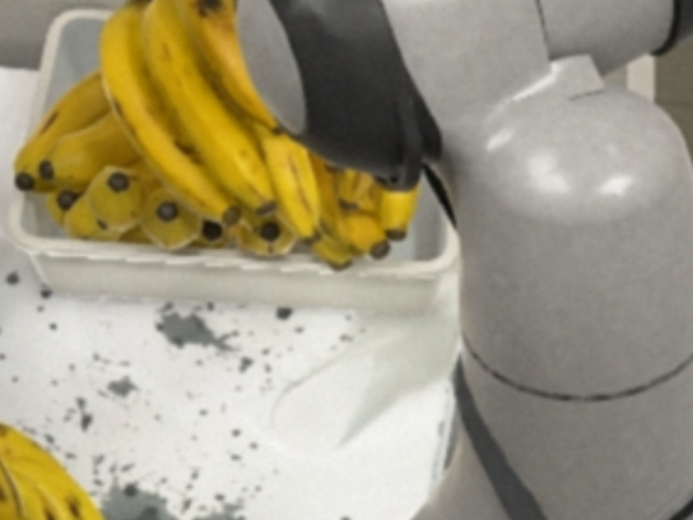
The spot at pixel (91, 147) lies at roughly 2.38 meters from the camera.
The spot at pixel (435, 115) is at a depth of 1.59 meters.
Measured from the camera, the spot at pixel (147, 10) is 2.34 meters away.
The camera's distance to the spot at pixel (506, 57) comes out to 1.59 meters.
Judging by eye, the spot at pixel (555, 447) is 1.65 meters from the camera.
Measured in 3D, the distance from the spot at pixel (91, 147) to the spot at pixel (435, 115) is 0.82 meters.
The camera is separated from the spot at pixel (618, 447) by 1.64 meters.
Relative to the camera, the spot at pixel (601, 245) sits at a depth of 1.58 meters.
